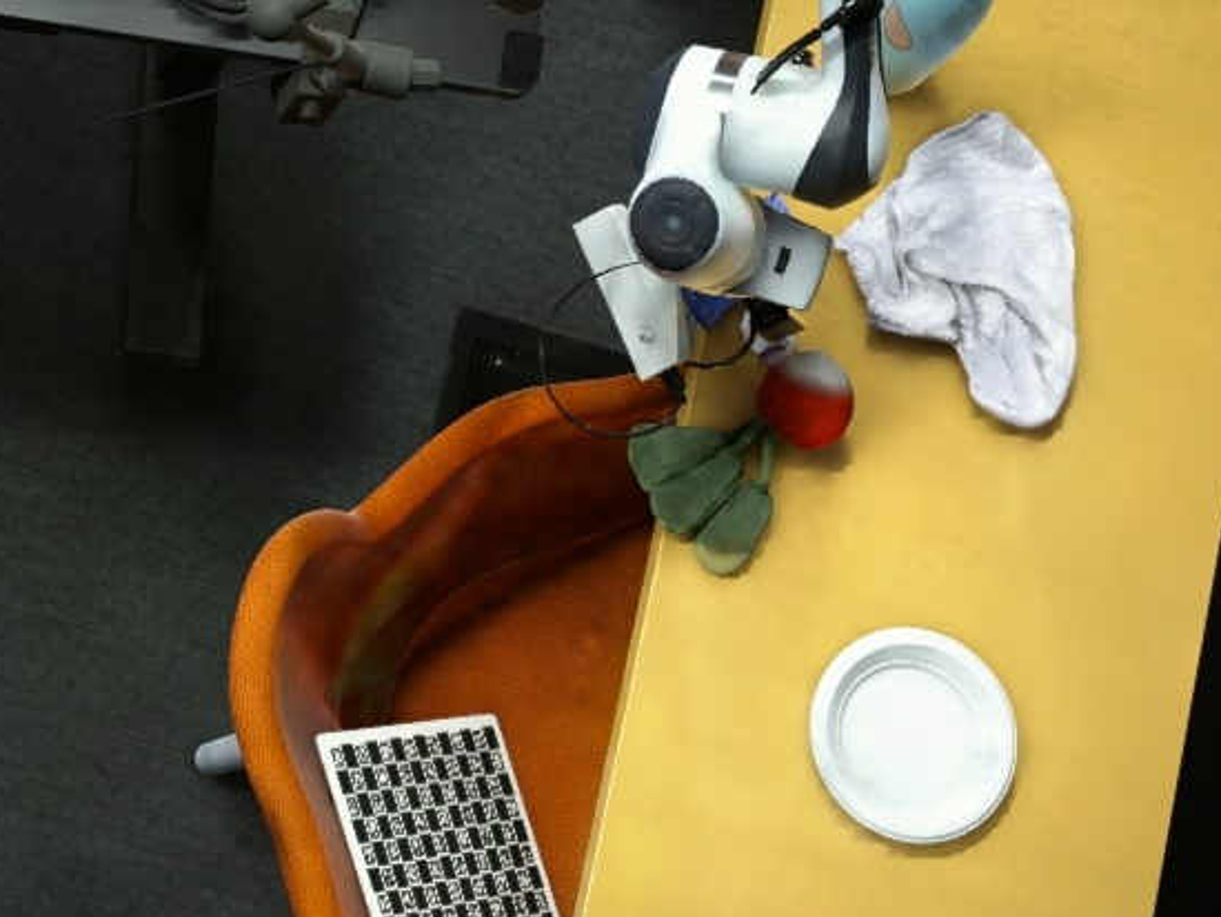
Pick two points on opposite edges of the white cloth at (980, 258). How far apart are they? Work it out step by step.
True span ≈ 19.8 cm
Endpoints: (892, 180), (1076, 344)
Span in pixels = √((1076 − 892)² + (344 − 180)²) = 246 px
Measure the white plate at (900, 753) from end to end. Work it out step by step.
True span ≈ 17.1 cm
Endpoints: (837, 658), (991, 812)
Span in pixels = √((991 − 837)² + (812 − 658)²) = 218 px
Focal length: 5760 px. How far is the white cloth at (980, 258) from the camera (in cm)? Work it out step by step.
Distance from the camera = focal length × true span / span in pixels = 5760 × 19.8 / 246 = 463.6 cm
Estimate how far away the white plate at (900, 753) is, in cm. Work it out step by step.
Distance from the camera = focal length × true span / span in pixels = 5760 × 17.1 / 218 = 451.8 cm
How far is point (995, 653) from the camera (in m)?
4.57
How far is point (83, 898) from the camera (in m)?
5.07
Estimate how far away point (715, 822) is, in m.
4.46
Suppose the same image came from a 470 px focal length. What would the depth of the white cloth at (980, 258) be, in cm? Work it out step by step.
Distance from the camera = focal length × true span / span in pixels = 470 × 19.8 / 246 = 37.8 cm
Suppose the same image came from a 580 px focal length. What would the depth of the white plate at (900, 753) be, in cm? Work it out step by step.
Distance from the camera = focal length × true span / span in pixels = 580 × 17.1 / 218 = 45.5 cm
